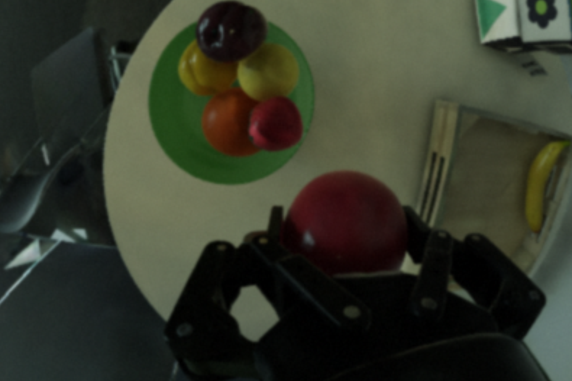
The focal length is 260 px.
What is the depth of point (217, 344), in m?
0.064
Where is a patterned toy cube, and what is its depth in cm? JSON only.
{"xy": [553, 26], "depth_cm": 14.2}
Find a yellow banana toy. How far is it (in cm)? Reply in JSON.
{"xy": [553, 148], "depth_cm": 28.2}
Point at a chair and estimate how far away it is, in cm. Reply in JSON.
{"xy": [70, 71], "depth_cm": 60.6}
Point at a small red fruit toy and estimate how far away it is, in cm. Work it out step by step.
Location: (267, 131)
Edge pixels: (268, 98), (281, 150)
Apparent size = sqrt((281 - 268)**2 + (150 - 98)**2) = 54 px
True size ~ 4.4 cm
Depth = focal length * true size / apparent size = 260 * 4.4 / 54 = 21.2 cm
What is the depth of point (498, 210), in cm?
36.3
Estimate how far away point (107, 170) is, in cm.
30.8
